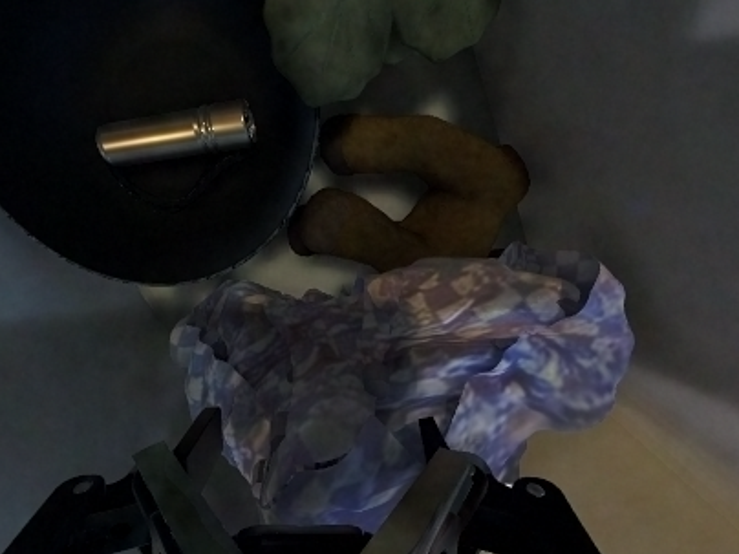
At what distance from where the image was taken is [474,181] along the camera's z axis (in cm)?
19.9

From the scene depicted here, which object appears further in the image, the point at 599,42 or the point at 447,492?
the point at 599,42

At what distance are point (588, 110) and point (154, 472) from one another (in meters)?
0.21

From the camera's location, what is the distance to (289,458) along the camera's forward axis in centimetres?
12.0

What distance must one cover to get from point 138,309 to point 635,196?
29.0 cm

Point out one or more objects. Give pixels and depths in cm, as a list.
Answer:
- brown soft toy [471, 169]: 19.4 cm
- small torch [138, 138]: 18.9 cm

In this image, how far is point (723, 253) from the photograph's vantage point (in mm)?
139

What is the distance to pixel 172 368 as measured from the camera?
0.25 meters

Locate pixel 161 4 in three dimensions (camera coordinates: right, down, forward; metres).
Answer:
(-0.117, -0.152, 0.186)

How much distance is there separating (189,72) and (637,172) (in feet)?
0.77

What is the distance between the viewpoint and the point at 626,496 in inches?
7.54

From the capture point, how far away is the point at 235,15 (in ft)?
0.62

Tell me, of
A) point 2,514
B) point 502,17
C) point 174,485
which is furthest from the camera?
point 502,17

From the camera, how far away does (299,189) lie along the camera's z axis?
17.7cm

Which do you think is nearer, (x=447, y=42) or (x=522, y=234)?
(x=447, y=42)

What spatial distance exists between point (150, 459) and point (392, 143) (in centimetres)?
17.1

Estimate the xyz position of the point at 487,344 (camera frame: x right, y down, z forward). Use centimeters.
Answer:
(5.2, 3.1, 17.3)

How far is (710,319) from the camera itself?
15.7 centimetres
